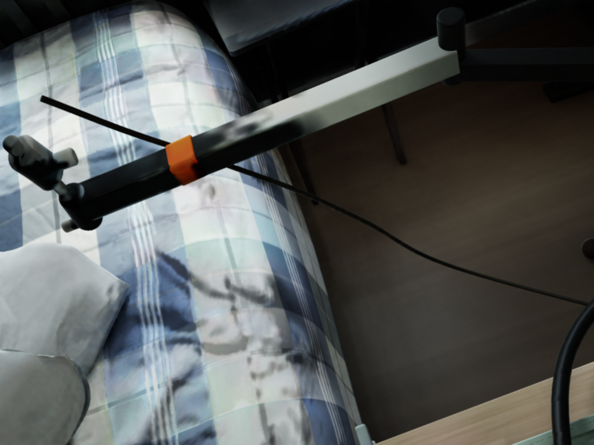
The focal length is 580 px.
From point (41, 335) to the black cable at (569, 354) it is 73.0 centimeters.
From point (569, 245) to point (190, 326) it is 110.3 centimeters.
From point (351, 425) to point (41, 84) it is 108.0 centimeters.
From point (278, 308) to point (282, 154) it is 110.3 centimeters.
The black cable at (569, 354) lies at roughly 67.5 centimeters from the camera.
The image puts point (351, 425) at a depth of 98.8 centimeters.
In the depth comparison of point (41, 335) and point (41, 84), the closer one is point (41, 335).
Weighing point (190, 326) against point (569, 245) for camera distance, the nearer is point (190, 326).
